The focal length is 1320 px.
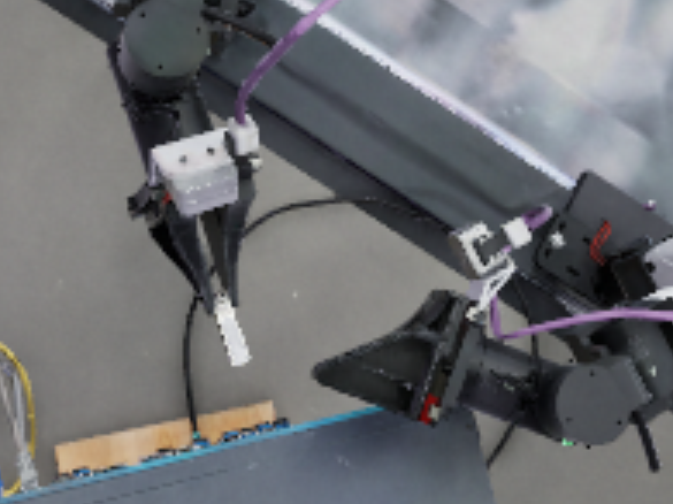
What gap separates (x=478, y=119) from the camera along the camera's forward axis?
1.50 meters

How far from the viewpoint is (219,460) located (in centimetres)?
105.6

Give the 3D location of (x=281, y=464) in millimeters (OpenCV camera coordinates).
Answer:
(-44, 168, 1066)

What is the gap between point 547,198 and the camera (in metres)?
1.50

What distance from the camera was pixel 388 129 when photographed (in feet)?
4.78

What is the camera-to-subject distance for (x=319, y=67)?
1446mm

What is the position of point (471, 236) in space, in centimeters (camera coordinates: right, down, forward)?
(10.5, -1.3, 102.5)

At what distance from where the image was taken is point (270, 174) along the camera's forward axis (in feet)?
4.65

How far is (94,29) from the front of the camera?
140.0 centimetres

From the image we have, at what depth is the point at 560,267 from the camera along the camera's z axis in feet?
4.79

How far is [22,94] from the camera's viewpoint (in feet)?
4.46
